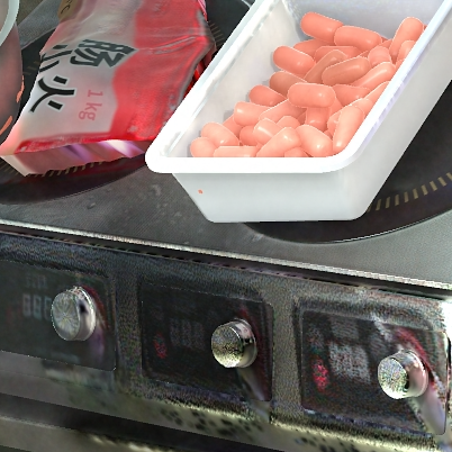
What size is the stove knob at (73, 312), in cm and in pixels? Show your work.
Actual span ≈ 4.2 cm
Edges: (73, 286), (73, 339)
Apparent span = 339 − 286 = 53 px
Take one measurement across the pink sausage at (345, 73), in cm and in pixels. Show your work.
Actual span ≈ 4.0 cm
Edges: (322, 82), (370, 64)
Apparent span = √((370 − 322)² + (82 − 64)²) = 51 px
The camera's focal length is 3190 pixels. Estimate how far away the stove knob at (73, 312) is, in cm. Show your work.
Depth = focal length × actual span ÷ apparent span = 3190 × 4.2 ÷ 53 = 252.8 cm
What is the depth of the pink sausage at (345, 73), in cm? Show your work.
Depth = focal length × actual span ÷ apparent span = 3190 × 4.0 ÷ 51 = 250.2 cm
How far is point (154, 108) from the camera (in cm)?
257.9
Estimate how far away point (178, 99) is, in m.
2.580
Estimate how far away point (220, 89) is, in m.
2.477
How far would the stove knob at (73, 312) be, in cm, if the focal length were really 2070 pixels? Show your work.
Depth = focal length × actual span ÷ apparent span = 2070 × 4.2 ÷ 53 = 164.0 cm
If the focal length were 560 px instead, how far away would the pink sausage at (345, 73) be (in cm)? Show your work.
Depth = focal length × actual span ÷ apparent span = 560 × 4.0 ÷ 51 = 43.9 cm
